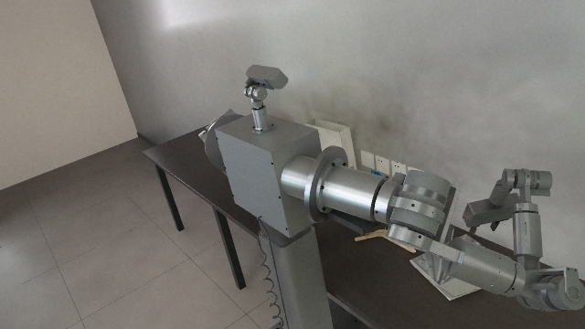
If I'm looking through this camera, how far away is the spot at pixel 216,155?
Around 5 ft.
what is distance of the spot at pixel 299,277 to the camera
Around 5 ft.
What distance separates the spot at pixel 349,1 from the spot at pixel 299,277?
Around 4 ft.
What's the depth to the spot at pixel 457,94?
Around 5 ft.
How far from the camera would you say the spot at pixel 100,322 is?
Around 9 ft.
